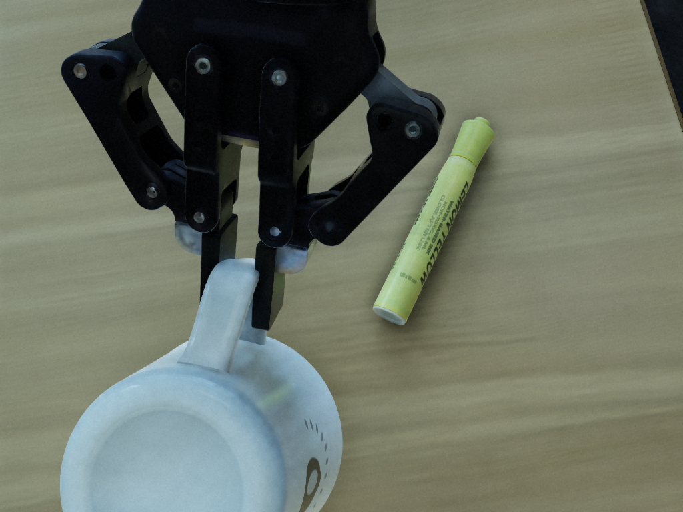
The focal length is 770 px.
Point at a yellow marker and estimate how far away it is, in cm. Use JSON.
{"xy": [421, 259], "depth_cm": 38.7}
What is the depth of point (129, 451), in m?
0.254
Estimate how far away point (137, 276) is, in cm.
41.3
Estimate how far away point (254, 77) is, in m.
0.254
